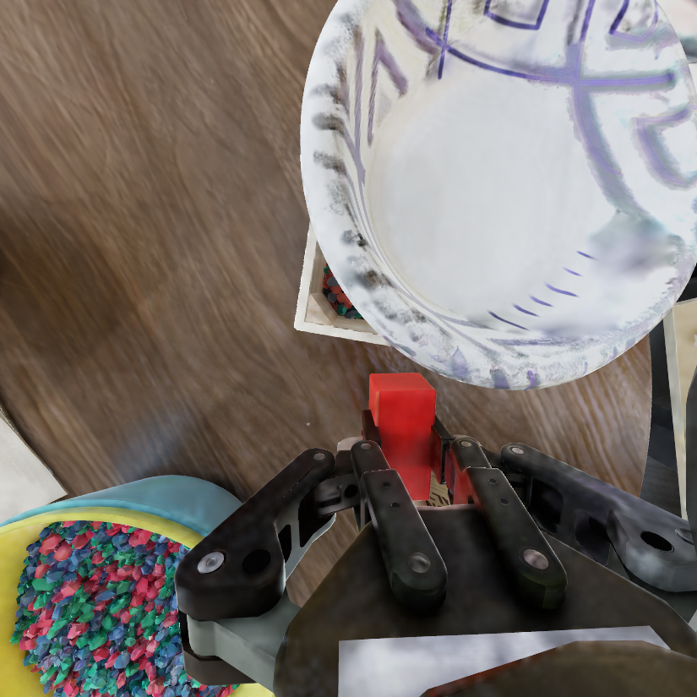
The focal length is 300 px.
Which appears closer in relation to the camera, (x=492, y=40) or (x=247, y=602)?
(x=247, y=602)

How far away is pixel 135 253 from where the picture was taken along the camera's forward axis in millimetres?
191

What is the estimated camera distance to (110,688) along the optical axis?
18.5cm

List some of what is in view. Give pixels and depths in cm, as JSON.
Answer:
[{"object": "colored pebbles", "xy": [129, 598], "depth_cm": 20.1}, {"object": "patterned bowl", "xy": [475, 42], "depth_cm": 10.5}]

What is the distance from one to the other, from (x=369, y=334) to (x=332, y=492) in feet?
0.22

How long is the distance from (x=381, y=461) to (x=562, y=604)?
0.06 metres

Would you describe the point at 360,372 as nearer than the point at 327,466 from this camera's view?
No

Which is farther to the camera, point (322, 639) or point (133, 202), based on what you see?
point (133, 202)

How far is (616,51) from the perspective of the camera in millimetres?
99

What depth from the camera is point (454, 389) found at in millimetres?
207

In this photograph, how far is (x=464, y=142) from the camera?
0.12 meters

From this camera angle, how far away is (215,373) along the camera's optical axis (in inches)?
8.13

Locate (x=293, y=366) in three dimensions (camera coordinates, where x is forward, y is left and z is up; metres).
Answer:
(0.205, 0.036, -0.010)

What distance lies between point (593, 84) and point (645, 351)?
0.18m

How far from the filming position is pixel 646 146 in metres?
0.10

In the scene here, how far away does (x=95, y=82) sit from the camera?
17.1 cm

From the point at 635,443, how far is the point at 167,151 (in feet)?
1.23

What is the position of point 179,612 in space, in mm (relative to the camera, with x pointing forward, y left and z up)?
(73, 38, -59)
